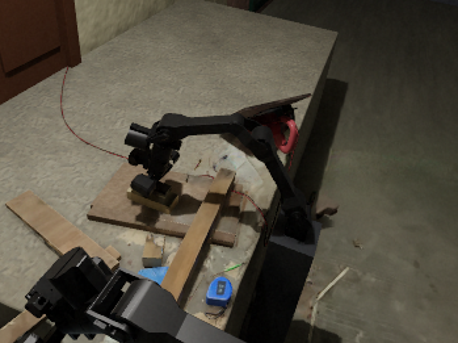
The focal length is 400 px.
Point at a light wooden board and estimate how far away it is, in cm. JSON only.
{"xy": [50, 218], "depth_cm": 114.4}
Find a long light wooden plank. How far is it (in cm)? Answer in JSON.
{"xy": [200, 226], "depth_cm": 112.7}
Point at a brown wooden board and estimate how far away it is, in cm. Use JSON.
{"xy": [155, 224], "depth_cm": 117.0}
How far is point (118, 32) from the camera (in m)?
2.269
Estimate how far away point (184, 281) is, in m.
0.984
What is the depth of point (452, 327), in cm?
184.2
